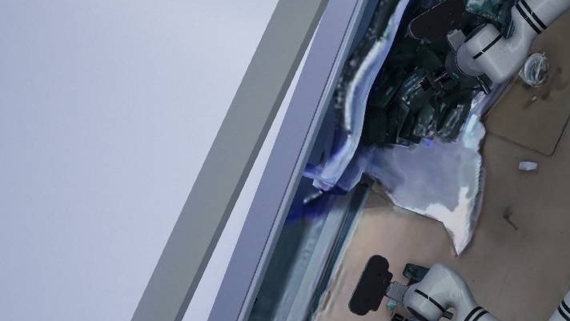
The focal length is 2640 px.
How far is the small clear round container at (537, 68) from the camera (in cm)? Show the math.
Physical span ≈ 5.6 cm
Edge pixels: (537, 53), (537, 87)
Span in the image = 87 − 53 = 34 px
Depth = focal length × physical span / span in the image = 2640 × 5.6 / 34 = 434.8 cm
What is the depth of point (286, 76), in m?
2.90
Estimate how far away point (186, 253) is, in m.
2.88
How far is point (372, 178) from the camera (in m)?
4.35
